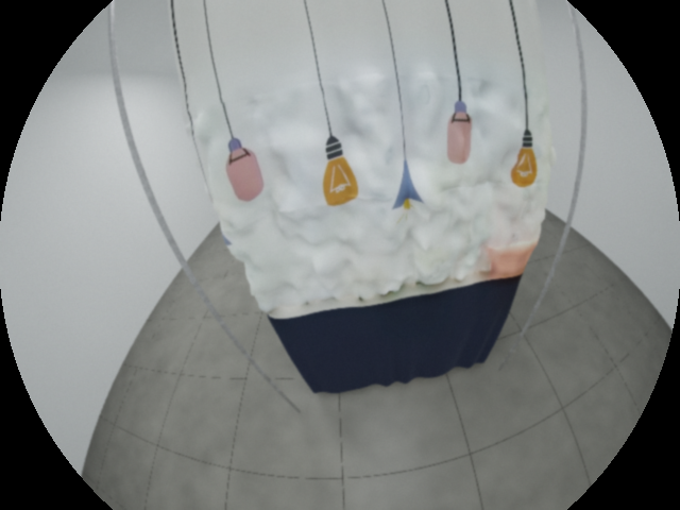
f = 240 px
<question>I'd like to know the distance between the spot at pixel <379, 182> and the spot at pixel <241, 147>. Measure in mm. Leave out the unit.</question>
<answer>306</answer>
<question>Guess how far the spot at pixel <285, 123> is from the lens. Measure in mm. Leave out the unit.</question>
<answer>429</answer>
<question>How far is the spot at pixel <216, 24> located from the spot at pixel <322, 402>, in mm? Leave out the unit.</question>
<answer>1520</answer>
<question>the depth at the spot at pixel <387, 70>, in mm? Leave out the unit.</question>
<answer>377</answer>
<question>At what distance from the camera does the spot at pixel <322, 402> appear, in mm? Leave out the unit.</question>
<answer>1100</answer>
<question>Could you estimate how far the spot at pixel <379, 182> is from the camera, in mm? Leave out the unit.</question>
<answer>483</answer>
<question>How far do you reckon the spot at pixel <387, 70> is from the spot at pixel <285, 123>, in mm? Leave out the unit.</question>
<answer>244</answer>
